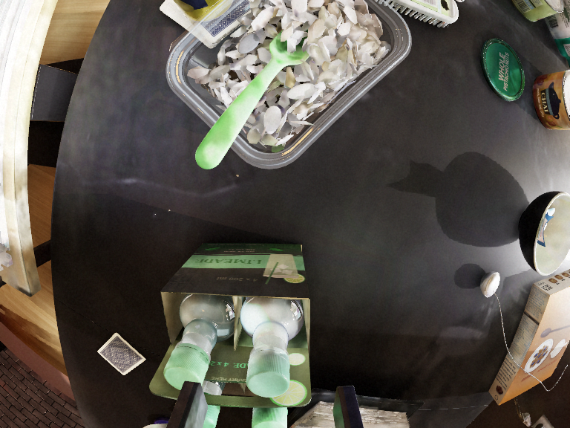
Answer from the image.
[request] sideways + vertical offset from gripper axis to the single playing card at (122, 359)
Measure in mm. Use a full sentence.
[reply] Aligning the claw with the single playing card at (122, 359) in the end effector's frame takes 259 millimeters left and 205 millimeters down.
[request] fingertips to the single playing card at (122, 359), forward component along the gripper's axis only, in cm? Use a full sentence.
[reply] For the fingertips to be even with the single playing card at (122, 359), the arm must advance 18.7 centimeters.
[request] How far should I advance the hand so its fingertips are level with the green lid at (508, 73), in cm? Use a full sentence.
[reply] For the fingertips to be even with the green lid at (508, 73), the arm must advance 18.2 centimeters.
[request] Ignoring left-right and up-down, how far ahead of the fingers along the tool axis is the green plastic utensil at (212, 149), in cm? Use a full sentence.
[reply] In the pointing direction, the distance still to close between the jaws and the green plastic utensil at (212, 149) is 10.9 centimeters.
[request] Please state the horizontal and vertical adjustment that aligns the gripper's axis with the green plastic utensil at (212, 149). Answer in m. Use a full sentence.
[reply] In the gripper's own frame, pointing the fingers straight at the green plastic utensil at (212, 149) calls for a shift of 0.046 meters left and 0.107 meters up.
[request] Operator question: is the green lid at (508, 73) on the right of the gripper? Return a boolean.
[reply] true
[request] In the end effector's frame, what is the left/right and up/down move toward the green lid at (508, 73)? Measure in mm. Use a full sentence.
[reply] To center the green lid at (508, 73) on the tool axis, the gripper moves 303 millimeters right and 232 millimeters up.
